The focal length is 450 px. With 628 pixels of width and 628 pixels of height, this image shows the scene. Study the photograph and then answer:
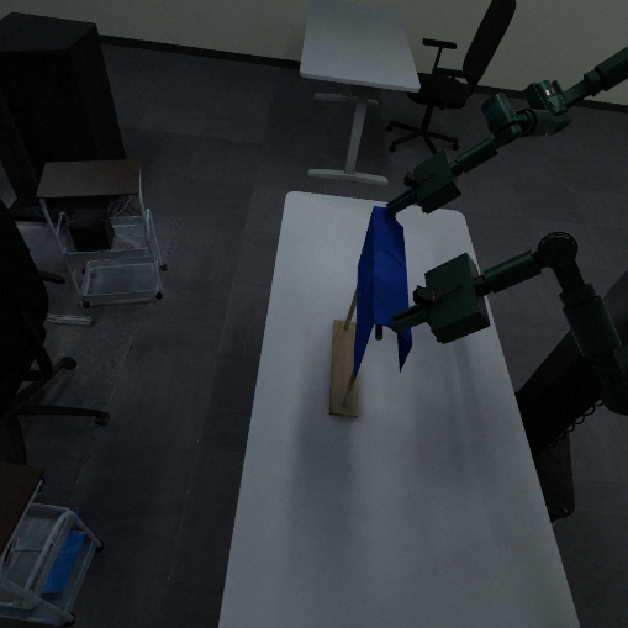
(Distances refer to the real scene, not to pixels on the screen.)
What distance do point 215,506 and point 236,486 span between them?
109 millimetres

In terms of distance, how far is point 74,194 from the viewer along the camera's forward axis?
1.886 m

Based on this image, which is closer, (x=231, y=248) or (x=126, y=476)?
(x=126, y=476)

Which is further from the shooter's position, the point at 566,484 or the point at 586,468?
the point at 586,468

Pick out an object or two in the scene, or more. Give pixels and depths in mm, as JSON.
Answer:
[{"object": "blue square cloth", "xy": [380, 243], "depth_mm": 1068}]

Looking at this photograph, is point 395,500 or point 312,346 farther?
point 312,346

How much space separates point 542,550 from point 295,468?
61.1 centimetres

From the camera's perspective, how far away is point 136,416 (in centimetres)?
195.9

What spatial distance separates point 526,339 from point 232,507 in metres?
1.801

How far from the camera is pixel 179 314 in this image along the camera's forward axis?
2.374 metres

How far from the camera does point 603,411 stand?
2.249 meters

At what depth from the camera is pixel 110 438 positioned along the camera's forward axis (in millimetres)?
1879

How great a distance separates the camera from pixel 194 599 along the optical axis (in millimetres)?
1526

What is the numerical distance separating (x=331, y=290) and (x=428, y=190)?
1.914 ft

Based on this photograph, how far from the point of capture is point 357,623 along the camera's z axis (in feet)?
2.967

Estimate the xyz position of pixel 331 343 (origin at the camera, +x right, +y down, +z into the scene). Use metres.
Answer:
(0.054, 0.093, 1.392)

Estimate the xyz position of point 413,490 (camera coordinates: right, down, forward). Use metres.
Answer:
(0.248, 0.438, 1.106)

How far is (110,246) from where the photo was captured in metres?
2.182
